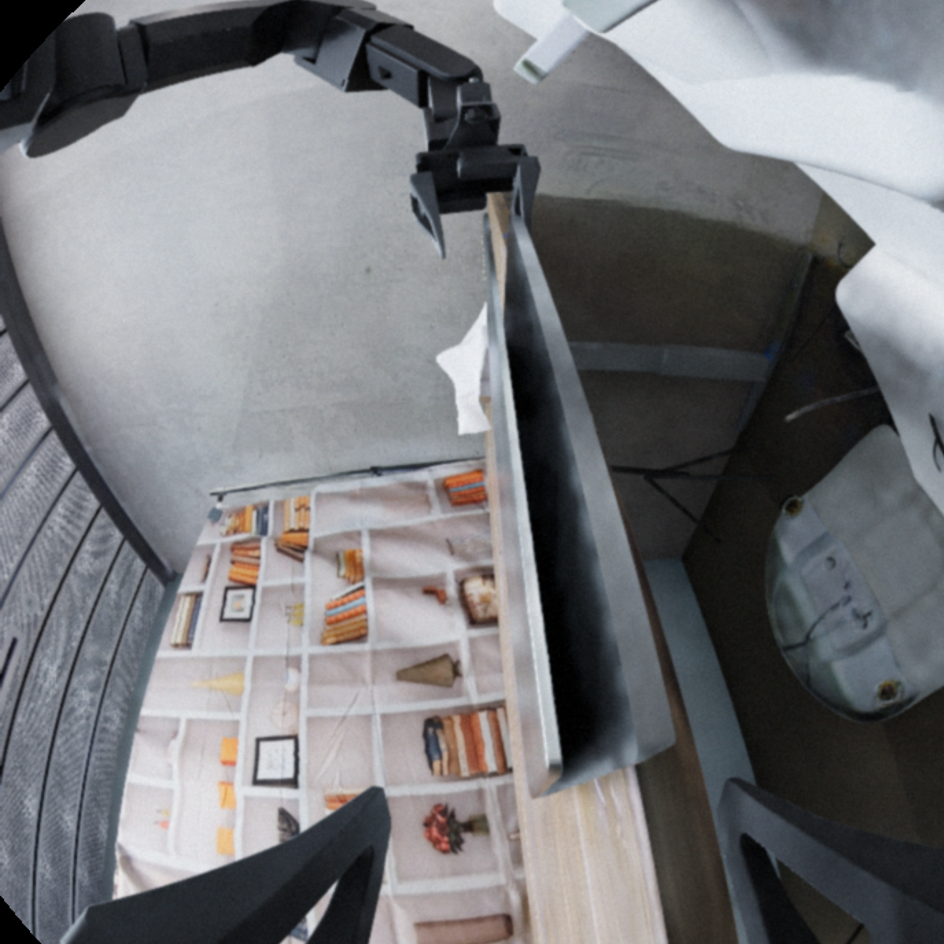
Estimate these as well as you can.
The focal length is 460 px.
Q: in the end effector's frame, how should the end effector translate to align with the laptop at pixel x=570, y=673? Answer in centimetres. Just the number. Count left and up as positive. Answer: -0.8, +0.3
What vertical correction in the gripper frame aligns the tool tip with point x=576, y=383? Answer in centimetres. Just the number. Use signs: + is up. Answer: +10.6
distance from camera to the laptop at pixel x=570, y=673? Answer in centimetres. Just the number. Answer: 15.4
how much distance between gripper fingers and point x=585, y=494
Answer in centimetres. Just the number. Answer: 8.6
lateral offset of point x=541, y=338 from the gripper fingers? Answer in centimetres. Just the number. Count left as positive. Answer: +0.1
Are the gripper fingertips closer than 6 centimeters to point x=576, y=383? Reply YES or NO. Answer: NO
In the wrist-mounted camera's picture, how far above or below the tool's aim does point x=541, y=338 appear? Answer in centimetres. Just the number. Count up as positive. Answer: +12.8
